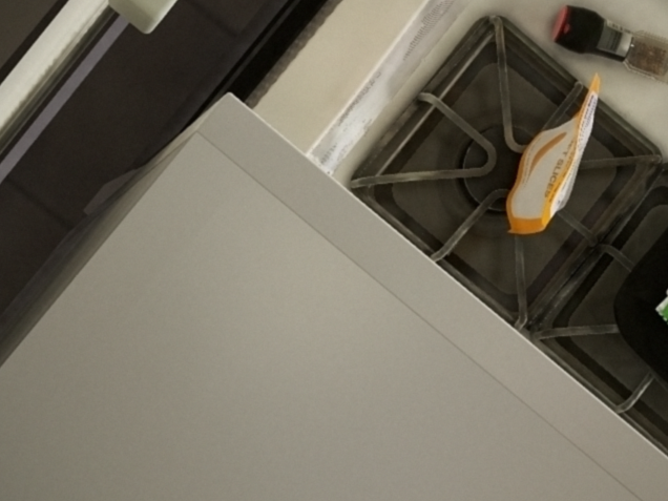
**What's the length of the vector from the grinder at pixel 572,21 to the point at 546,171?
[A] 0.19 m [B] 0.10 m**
A

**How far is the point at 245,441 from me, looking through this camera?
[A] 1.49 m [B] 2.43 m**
B

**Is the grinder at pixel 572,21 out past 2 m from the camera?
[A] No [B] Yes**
B

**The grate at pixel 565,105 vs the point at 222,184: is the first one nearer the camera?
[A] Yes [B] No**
B

